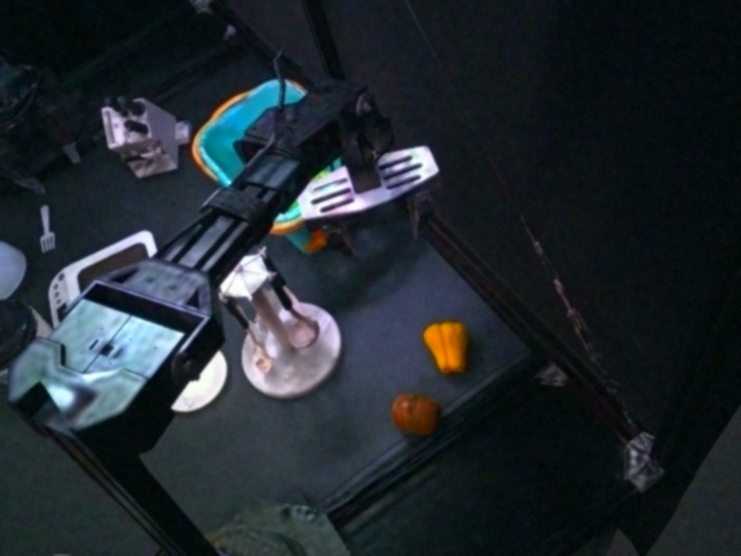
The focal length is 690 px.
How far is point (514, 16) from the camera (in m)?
0.498
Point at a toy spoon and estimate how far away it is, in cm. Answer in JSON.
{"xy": [258, 357], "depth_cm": 88.7}
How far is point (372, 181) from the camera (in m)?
0.699
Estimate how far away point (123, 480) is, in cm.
44.2
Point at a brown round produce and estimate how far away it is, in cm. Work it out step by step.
Pixel: (418, 410)
Opposite edges: (391, 411), (440, 418)
Size in pixels = sqrt((440 - 391)^2 + (418 - 411)^2) = 49 px
Real size ≈ 6.0 cm
Distance from the camera = focal length * real size / size in pixels = 690 * 6.0 / 49 = 84.5 cm
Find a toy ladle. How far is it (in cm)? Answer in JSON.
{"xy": [301, 337], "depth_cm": 89.2}
